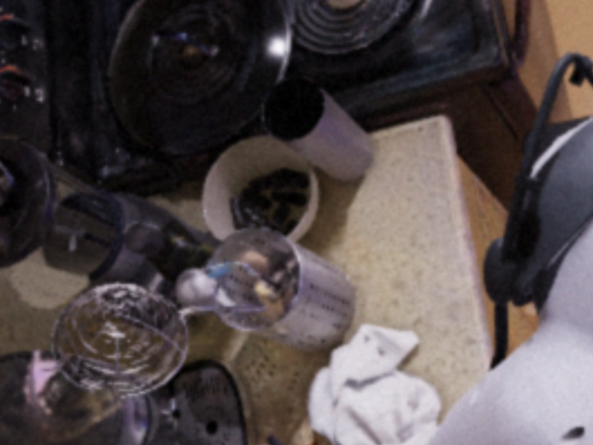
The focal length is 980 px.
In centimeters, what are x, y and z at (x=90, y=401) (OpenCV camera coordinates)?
(-21.4, 18.6, 100.7)

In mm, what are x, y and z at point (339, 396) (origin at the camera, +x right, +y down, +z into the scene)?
(48, 206, 1174)

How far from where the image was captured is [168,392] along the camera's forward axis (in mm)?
1306

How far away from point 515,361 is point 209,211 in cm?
82.0

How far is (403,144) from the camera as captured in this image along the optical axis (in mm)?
1280

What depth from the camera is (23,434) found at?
1017mm

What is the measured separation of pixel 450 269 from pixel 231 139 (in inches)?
12.84

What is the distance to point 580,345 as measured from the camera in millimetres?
491

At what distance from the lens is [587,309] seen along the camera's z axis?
48.8 centimetres

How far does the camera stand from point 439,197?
124.5 centimetres

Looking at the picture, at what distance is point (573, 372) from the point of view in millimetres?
482

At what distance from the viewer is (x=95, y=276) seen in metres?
1.223
